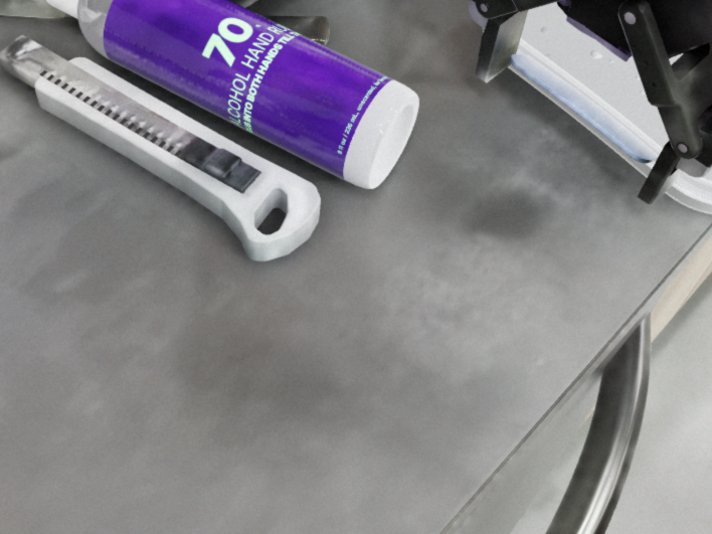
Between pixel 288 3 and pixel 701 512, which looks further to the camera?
pixel 701 512

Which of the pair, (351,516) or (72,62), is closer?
(351,516)

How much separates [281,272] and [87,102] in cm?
11.5

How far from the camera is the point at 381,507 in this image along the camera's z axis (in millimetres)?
370

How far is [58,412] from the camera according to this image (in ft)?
1.244

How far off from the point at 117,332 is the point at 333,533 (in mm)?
115

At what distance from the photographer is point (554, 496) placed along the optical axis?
128.7 centimetres

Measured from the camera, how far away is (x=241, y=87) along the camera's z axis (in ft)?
1.379

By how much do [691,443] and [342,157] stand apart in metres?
1.061

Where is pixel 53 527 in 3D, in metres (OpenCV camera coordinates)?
(-0.106, 0.091, 0.357)

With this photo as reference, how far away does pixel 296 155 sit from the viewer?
434mm

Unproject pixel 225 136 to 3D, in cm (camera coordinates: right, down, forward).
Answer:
(-5.8, -5.9, 45.4)

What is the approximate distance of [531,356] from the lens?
40.7cm

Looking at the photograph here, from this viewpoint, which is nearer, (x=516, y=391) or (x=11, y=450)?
(x=11, y=450)

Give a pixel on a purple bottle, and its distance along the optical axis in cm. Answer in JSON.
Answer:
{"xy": [342, 118], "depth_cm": 40.9}

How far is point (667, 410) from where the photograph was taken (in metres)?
1.362

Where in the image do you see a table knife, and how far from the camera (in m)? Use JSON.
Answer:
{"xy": [14, 3], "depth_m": 0.483}

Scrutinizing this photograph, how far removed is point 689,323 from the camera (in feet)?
4.709

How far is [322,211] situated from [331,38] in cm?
10.2
